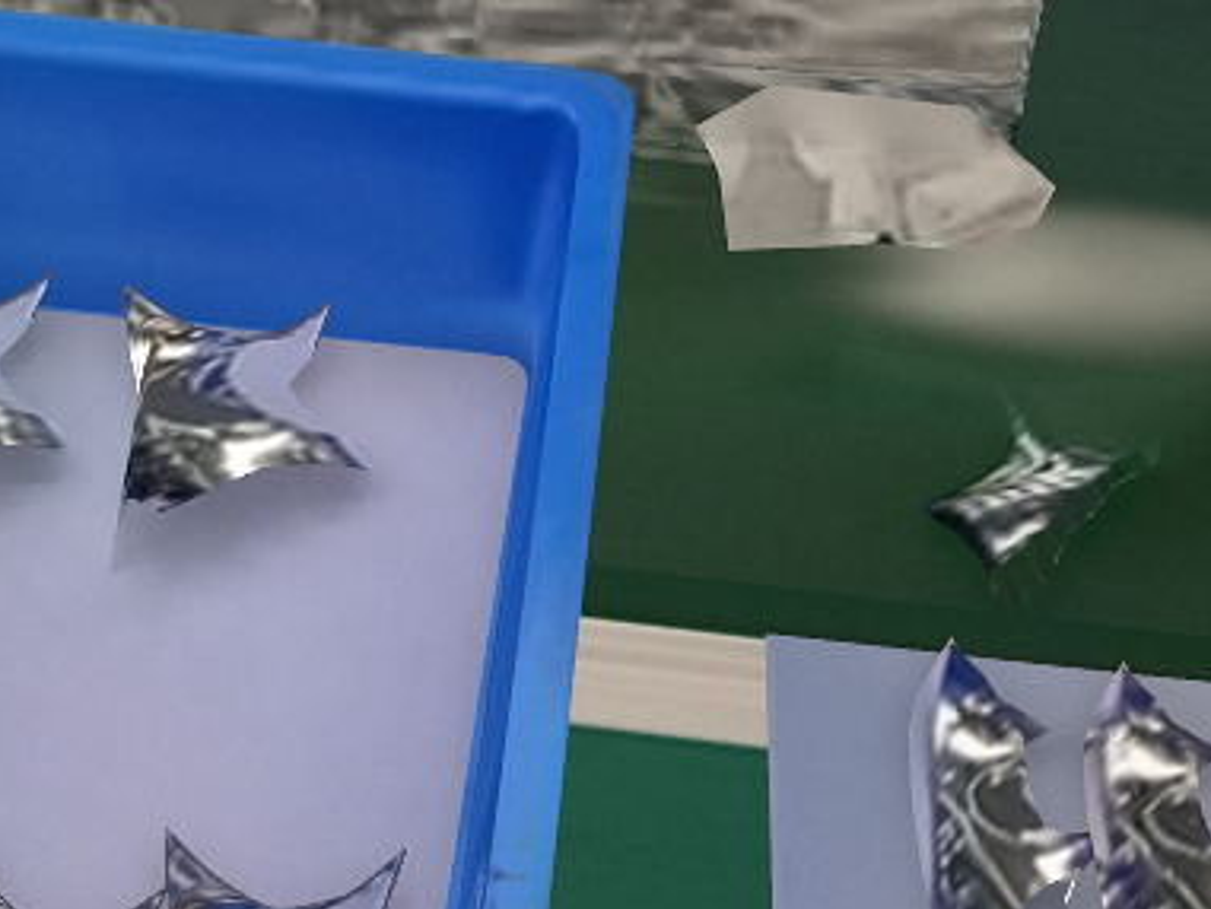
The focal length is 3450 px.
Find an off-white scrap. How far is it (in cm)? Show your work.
Location: (812, 173)
Edges: (719, 168), (1032, 168)
Size in pixels = 1032 − 719 = 313 px
Physical size ≈ 11.4 cm
Distance from the camera = focal length × physical size ÷ size in pixels = 3450 × 11.4 ÷ 313 = 125.7 cm
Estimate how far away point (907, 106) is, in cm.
124.5
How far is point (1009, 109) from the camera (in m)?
1.250
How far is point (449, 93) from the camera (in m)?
0.892
